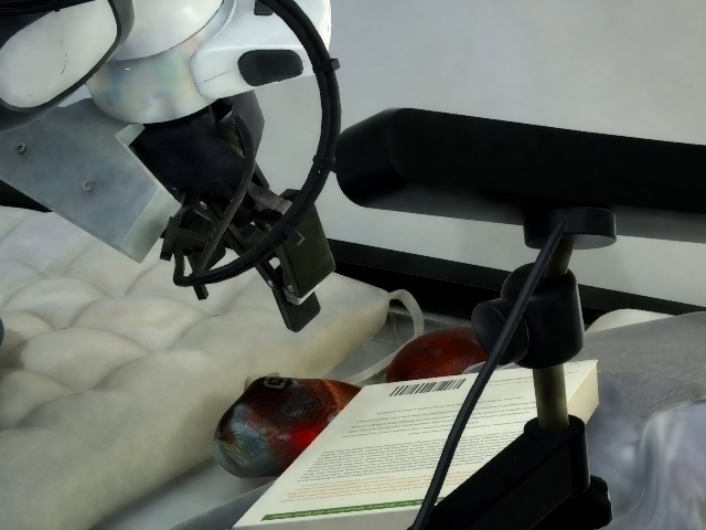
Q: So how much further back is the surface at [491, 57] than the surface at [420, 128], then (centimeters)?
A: 82.7 cm
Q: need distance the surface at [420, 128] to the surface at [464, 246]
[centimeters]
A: 90.1 cm
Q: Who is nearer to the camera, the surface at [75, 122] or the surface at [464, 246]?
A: the surface at [75, 122]
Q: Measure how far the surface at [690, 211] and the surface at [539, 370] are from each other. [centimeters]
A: 7.9 cm
